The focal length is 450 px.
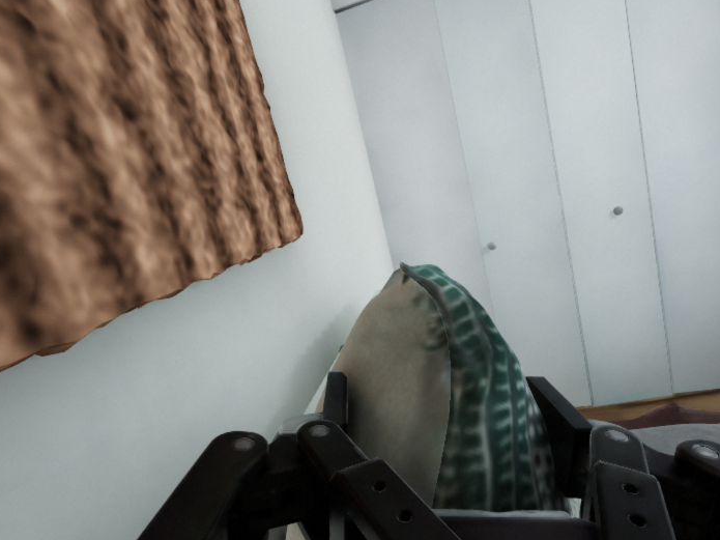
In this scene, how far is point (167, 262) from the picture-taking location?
0.57 metres

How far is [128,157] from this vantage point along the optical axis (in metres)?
0.54

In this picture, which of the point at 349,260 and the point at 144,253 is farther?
the point at 349,260

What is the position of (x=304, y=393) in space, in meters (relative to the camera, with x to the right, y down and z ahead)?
(-0.119, 0.263, 0.954)

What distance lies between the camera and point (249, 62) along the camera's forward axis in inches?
37.93

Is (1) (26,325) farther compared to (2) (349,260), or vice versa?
(2) (349,260)

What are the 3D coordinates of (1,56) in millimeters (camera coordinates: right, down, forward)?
(-323, -192, 407)

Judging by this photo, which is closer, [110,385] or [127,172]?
[110,385]

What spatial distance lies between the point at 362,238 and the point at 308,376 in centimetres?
85.2

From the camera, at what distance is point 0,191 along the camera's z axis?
0.38 m

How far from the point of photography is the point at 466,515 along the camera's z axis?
0.09 m

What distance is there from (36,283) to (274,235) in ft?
1.74

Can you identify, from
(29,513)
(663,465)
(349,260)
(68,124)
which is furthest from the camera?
(349,260)

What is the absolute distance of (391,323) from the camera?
136mm

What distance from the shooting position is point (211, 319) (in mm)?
682

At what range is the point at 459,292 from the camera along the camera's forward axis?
13.0cm

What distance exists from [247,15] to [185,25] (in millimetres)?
378

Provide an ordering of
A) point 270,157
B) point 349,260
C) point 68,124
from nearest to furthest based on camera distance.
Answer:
point 68,124 < point 270,157 < point 349,260

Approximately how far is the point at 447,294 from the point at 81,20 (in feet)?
1.93

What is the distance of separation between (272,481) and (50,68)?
52.5 centimetres

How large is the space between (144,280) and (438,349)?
0.49 m

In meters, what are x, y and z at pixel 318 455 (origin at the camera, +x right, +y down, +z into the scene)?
(-0.009, 0.043, 0.103)

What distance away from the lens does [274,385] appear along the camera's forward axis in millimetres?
832
